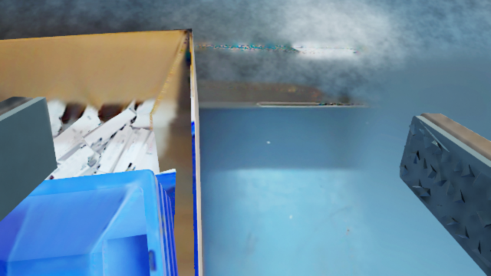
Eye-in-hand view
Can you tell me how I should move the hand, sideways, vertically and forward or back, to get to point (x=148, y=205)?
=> left by 8.6cm, down by 15.3cm, forward by 20.7cm
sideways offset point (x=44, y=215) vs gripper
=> left by 21.4cm
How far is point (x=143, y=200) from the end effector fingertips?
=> about 31.3cm
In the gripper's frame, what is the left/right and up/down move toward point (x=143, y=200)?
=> left by 10.2cm, down by 16.9cm
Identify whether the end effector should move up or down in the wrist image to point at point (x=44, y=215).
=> down
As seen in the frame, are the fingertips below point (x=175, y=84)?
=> yes
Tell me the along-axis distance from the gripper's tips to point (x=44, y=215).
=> about 24.6cm
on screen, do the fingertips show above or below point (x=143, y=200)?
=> above
